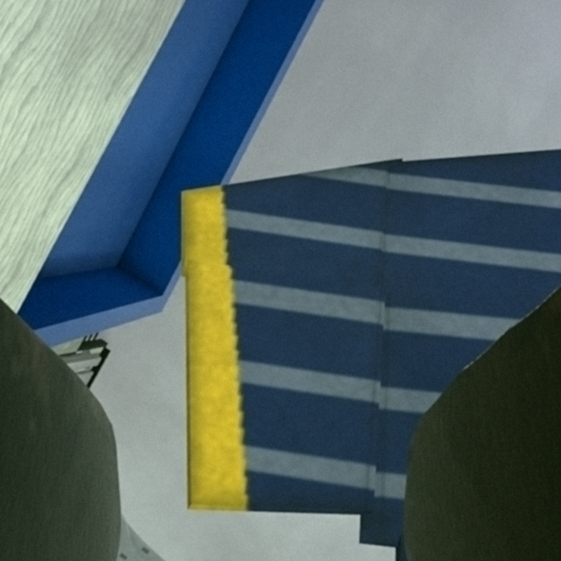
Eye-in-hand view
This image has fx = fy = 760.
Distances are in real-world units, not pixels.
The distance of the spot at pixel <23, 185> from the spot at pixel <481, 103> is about 21.9 inches.
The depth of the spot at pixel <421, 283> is 9.9 inches.
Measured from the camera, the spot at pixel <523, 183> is 10.7 inches away.
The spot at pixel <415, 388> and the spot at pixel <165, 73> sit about 17.6 inches from each other.
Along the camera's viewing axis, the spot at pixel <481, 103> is 30.5 inches out.
